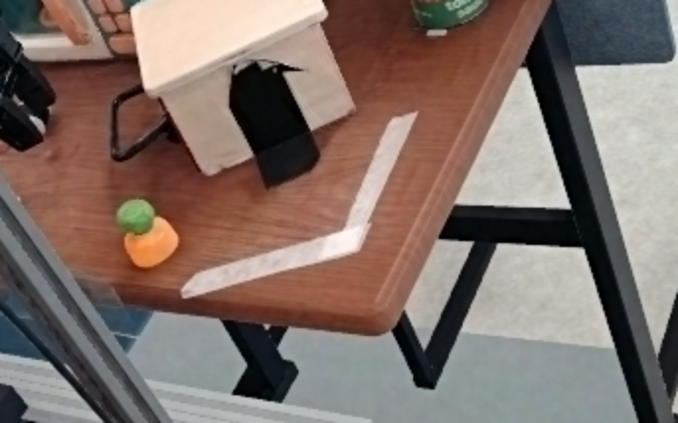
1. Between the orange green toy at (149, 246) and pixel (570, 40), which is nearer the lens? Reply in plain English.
The closer one is the orange green toy at (149, 246).
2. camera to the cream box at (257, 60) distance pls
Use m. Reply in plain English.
I'd estimate 0.859 metres.
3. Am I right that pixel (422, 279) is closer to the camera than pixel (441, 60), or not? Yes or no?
no
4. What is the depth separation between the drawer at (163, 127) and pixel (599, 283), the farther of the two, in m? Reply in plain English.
by 0.251 metres
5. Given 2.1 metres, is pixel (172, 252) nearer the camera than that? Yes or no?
yes
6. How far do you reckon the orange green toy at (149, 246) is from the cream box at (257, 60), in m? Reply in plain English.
approx 0.161 metres
